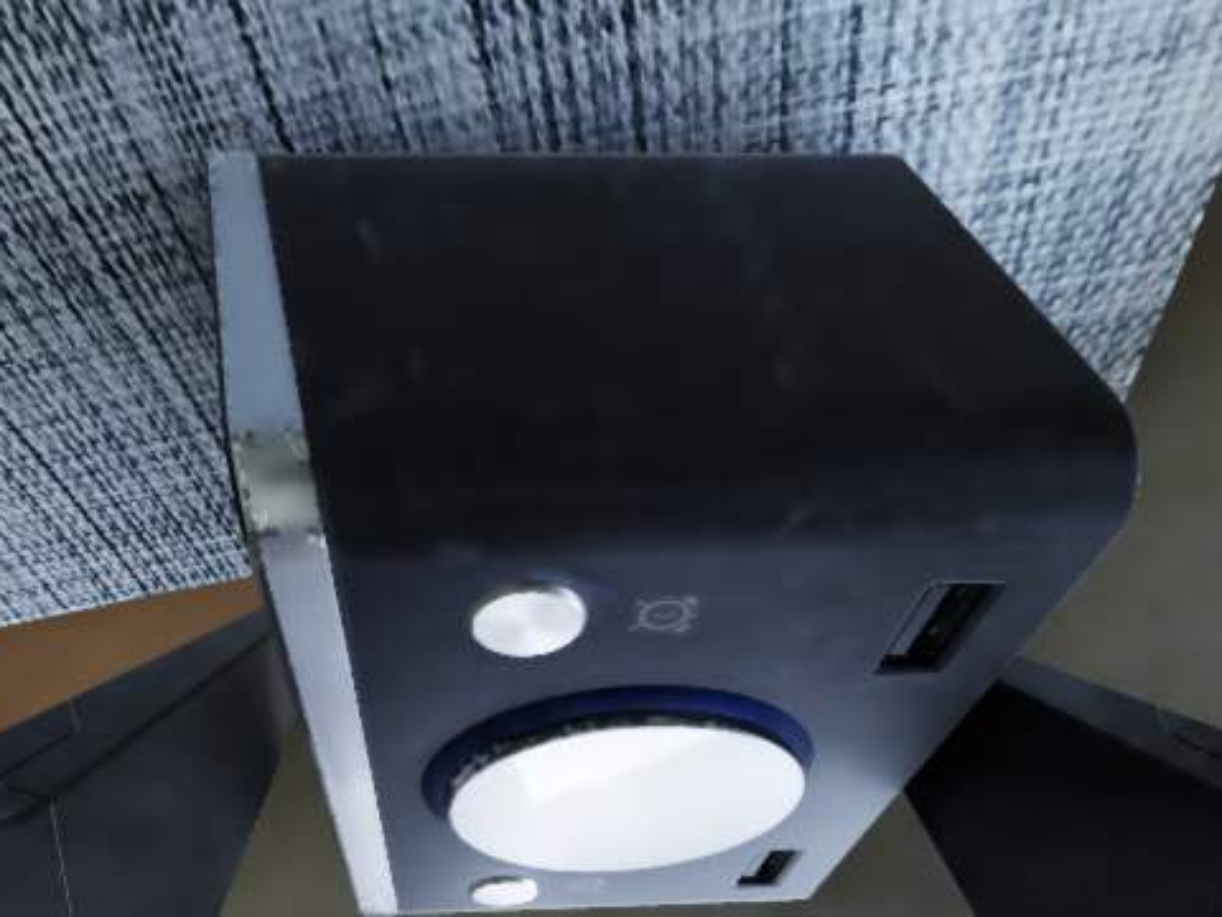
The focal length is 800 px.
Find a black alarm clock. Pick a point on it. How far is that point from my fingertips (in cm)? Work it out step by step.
Where the fingertips would meet: pixel (562, 644), depth ≈ 10.9 cm
Black alarm clock: pixel (749, 436), depth ≈ 6.0 cm
Ahead = object depth - fingertip depth = 6.0 - 10.9 = -4.9 cm
Right of the fingertips ≈ 1.0 cm
Down from the fingertips ≈ -2.7 cm
Straight-line distance = √(ahead² + right² + down²) = √((-4.9)² + 1.0² + (-2.7)²) = 5.7 cm
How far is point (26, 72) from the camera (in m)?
0.101
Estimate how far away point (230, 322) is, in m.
0.068
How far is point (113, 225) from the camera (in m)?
0.115
